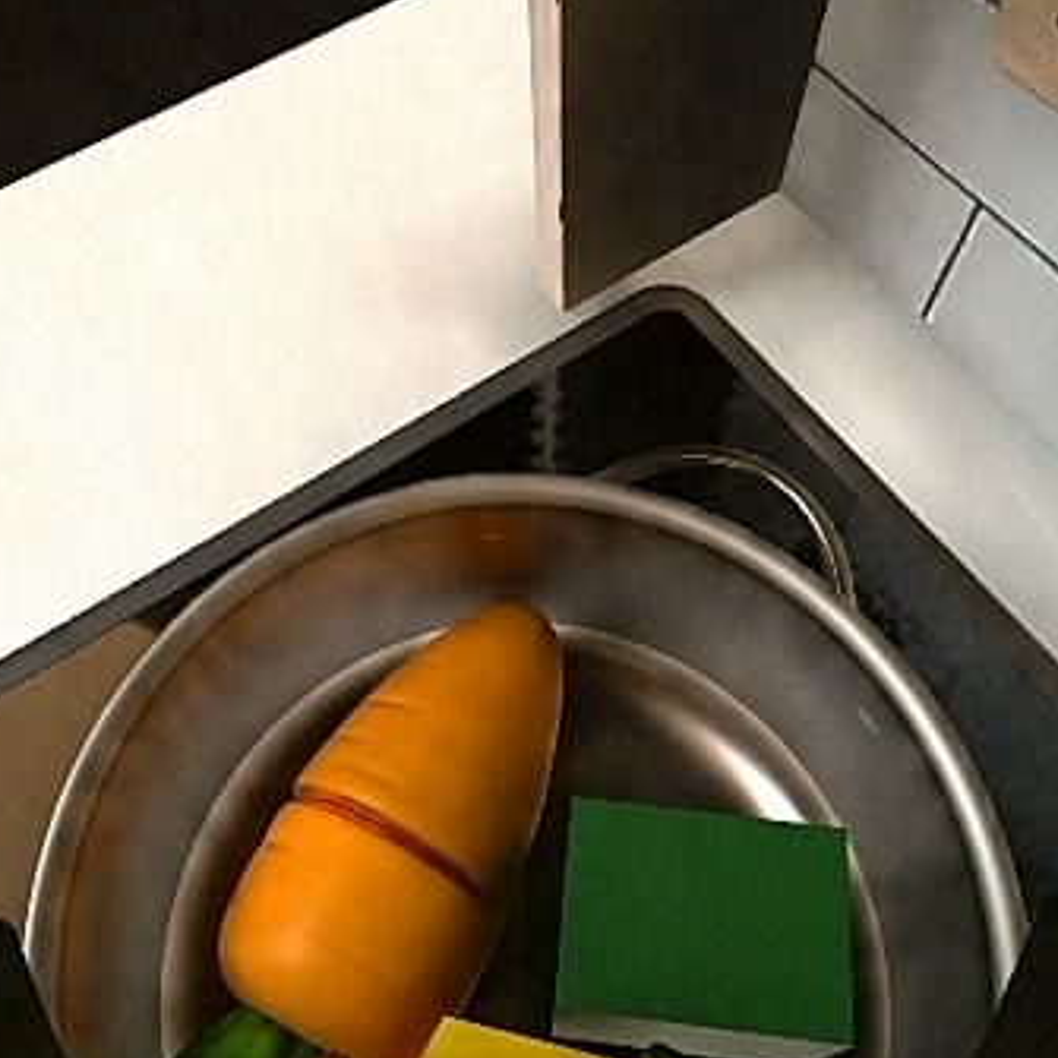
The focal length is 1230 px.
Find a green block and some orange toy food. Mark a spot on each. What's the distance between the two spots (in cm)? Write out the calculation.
Green block: pixel (667, 920), depth ≈ 16.0 cm
Orange toy food: pixel (446, 734), depth ≈ 17.9 cm
Difference in the image plane ≈ 3.5 cm
Depth difference = 17.9 - 16.0 = 1.9 cm
Straight-line distance = sqrt(difference in the image plane^2 + depth difference^2) = sqrt(3.5^2 + 1.9^2) = 4.0 cm
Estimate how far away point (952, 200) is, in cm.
23.2
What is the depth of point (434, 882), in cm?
16.8
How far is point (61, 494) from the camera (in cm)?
24.9
